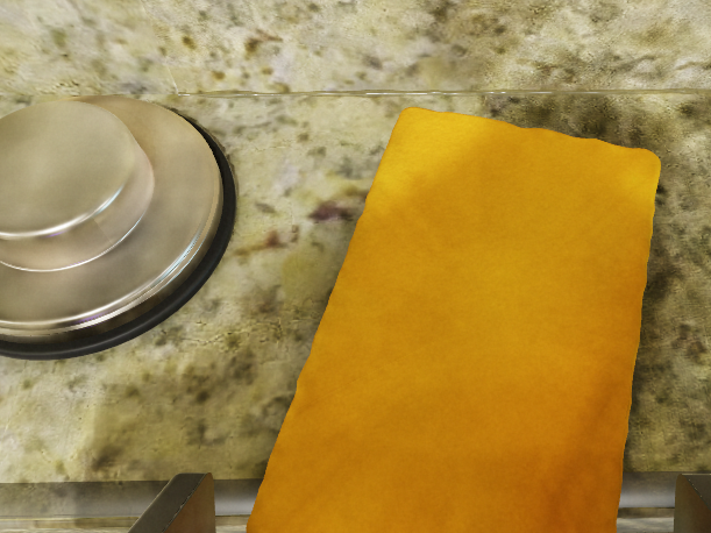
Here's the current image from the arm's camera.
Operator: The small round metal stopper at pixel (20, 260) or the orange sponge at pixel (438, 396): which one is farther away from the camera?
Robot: The small round metal stopper
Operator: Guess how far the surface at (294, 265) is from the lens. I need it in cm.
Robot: 19.0 cm
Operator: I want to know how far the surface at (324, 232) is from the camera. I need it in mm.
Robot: 194 mm
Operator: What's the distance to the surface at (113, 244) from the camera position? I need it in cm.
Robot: 18.2 cm
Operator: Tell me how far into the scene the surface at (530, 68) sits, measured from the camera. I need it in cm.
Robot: 20.6 cm
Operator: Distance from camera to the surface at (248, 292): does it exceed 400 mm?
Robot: No
